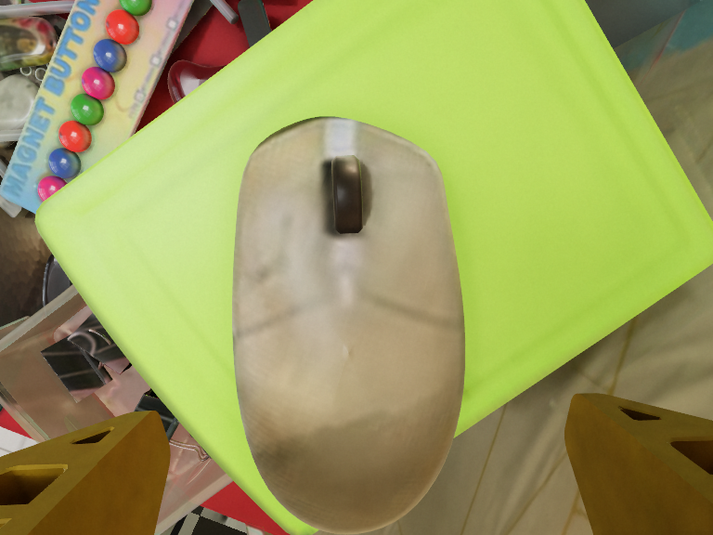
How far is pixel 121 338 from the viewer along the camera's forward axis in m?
0.14

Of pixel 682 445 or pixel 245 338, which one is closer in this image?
pixel 682 445

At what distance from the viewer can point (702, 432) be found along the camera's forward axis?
0.234ft

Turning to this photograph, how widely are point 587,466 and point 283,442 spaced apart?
6.7cm

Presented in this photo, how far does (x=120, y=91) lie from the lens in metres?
0.30

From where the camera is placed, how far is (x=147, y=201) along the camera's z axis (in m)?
0.13

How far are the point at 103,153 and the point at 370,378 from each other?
287 mm

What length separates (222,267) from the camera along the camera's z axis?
0.454 feet

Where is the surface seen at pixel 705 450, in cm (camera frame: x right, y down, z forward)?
(5.5, 2.9, 7.1)

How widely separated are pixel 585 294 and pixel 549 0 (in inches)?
3.50

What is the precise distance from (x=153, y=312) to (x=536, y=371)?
0.12 meters

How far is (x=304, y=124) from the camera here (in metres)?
0.12

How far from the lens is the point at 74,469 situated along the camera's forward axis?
0.07 metres

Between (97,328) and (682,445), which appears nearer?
(682,445)

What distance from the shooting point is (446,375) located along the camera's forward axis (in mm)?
114

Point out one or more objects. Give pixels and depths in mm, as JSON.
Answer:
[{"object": "computer mouse", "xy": [307, 350], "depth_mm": 107}]

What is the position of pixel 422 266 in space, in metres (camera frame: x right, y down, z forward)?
(0.016, 0.000, 0.111)

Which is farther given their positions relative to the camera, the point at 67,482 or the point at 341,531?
the point at 341,531
